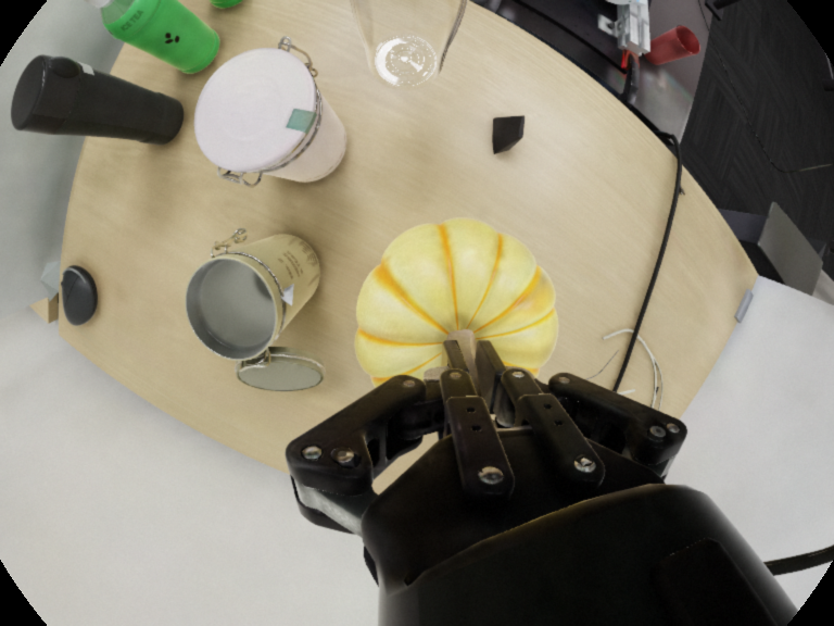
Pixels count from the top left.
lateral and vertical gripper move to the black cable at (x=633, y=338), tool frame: 309mm right; 92mm down
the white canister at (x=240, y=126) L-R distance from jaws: 141mm left
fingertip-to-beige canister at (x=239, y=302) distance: 261mm
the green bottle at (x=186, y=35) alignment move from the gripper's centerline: 266mm left; 293mm up
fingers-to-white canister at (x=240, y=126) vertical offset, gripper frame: 139mm up
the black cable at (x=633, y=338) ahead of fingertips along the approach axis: 229mm
